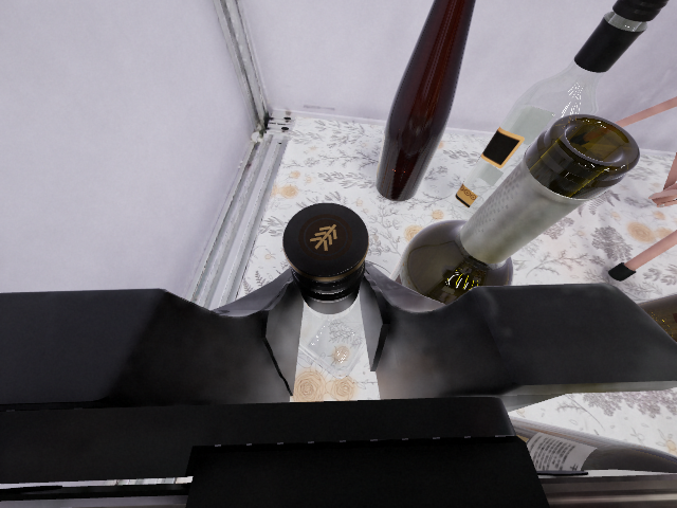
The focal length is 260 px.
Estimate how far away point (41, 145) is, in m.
0.205
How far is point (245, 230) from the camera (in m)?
0.420
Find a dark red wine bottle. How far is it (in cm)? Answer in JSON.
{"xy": [435, 48], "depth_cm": 24.1}
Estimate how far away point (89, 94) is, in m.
0.234
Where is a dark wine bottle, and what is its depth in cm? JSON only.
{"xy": [570, 175], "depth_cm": 8.4}
